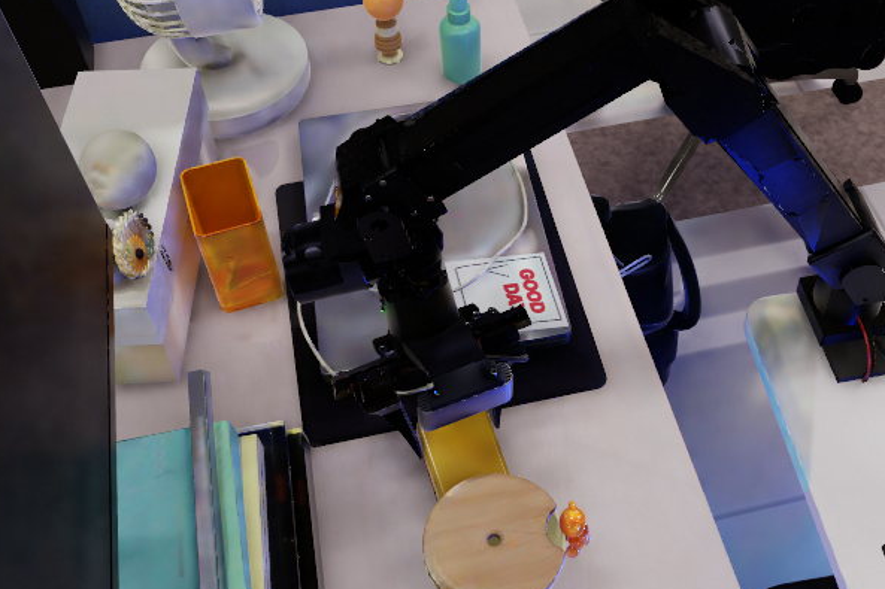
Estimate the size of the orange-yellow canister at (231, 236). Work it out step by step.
Real span ≈ 14.0 cm
Edge pixels: (210, 164), (252, 306)
Span in the image = √((252 - 210)² + (306 - 164)²) = 148 px
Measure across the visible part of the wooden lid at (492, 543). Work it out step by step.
Real span ≈ 9.1 cm
Edge pixels: (423, 556), (547, 533)
Span in the image = √((547 - 423)² + (556 - 533)²) = 126 px
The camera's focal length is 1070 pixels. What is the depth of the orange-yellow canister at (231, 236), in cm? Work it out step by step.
Depth = focal length · real span / span in the image = 1070 · 14.0 / 148 = 101.2 cm
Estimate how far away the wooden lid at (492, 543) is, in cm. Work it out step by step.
Depth = focal length · real span / span in the image = 1070 · 9.1 / 126 = 77.3 cm
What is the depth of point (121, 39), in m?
1.274
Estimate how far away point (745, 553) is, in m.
1.639
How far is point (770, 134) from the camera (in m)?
0.764
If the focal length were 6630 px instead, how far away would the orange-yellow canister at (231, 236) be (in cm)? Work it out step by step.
Depth = focal length · real span / span in the image = 6630 · 14.0 / 148 = 627.2 cm
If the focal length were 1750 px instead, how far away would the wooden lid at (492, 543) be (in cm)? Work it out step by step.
Depth = focal length · real span / span in the image = 1750 · 9.1 / 126 = 126.4 cm
